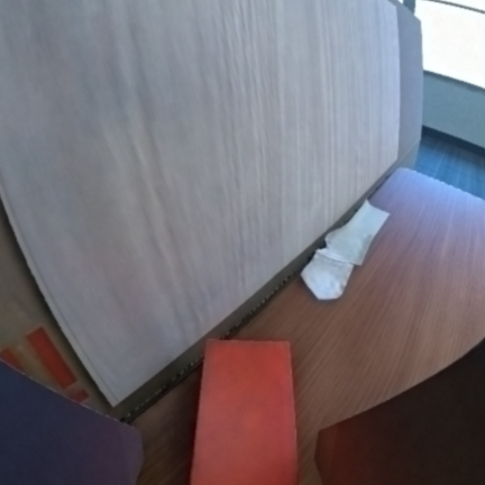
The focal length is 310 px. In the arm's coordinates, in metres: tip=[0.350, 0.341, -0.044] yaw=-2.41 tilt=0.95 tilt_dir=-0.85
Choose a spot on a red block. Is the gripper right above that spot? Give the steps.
Red block: at (241, 391)
Spot straight below the gripper: (229, 457)
Offset right in the picture ≈ 0.004 m
Offset up in the picture ≈ 0.018 m
Picture right, in the arm's axes = (cos(yaw), sin(yaw)) = (cos(-2.41), sin(-2.41)) = (-0.744, -0.668)
Picture up, in the arm's axes = (-sin(yaw), cos(yaw)) = (0.668, -0.744)
Move = offset right * picture right + offset up * picture up = 0.004 * (-0.744, -0.668) + 0.018 * (0.668, -0.744) = (0.009, -0.016) m
New position = tip + move = (0.350, 0.341) + (0.009, -0.016) = (0.359, 0.325) m
Distance to move = sqrt(0.009^2 + (-0.016)^2) = 0.018 m
Lined up (within 0.02 m)? 0.018 < 0.02, so yes
